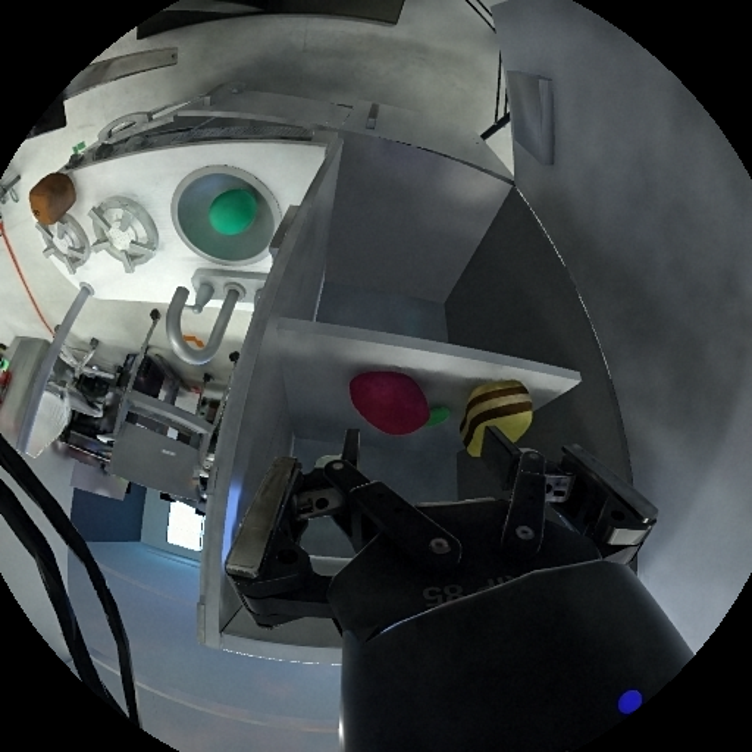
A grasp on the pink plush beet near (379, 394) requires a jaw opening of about fifty-eight millimetres.
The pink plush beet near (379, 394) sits one hundred seventy-seven millimetres from the camera.
